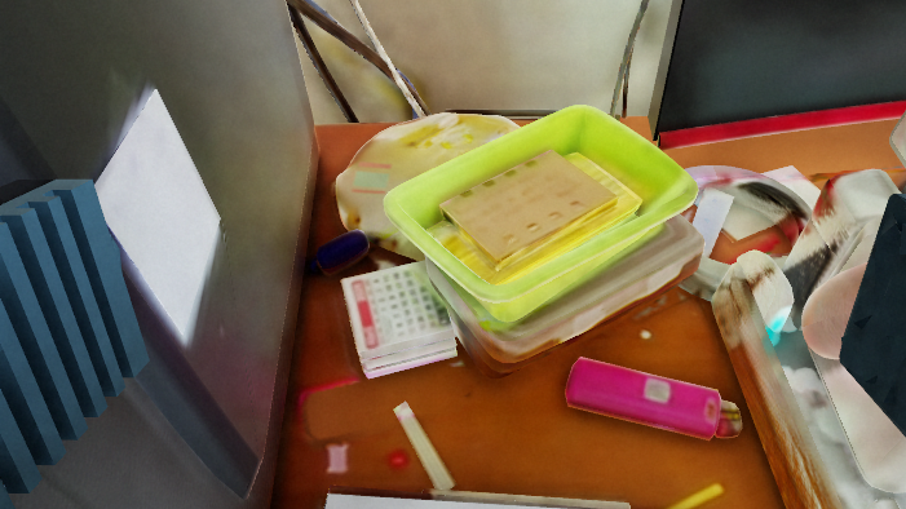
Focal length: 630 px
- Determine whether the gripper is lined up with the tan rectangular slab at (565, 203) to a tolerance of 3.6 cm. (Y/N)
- N
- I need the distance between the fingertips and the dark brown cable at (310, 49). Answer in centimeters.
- 40.4 cm.
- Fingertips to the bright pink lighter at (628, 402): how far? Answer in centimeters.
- The bright pink lighter at (628, 402) is 22.4 cm away.
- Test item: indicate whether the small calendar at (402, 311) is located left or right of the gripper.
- My answer: left.
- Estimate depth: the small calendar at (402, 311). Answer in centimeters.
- Roughly 30.6 cm.
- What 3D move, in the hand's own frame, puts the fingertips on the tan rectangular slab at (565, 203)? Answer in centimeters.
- In the gripper's own frame, the offset from the fingertips to the tan rectangular slab at (565, 203) is 3.2 cm right, 6.0 cm down and 21.1 cm forward.
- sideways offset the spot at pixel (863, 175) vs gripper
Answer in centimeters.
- It's 15.0 cm right.
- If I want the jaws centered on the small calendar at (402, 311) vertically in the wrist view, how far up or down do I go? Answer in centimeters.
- Just 11.2 cm down.
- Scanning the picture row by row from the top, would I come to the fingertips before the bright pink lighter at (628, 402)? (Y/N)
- Y.
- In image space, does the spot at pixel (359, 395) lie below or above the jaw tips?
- The spot at pixel (359, 395) appears below the jaw tips in the picture.
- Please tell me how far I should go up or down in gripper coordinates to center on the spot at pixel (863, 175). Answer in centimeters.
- The TCP, moving up or down in gripper coordinates to center on the spot at pixel (863, 175), needs to go 3.9 cm down.
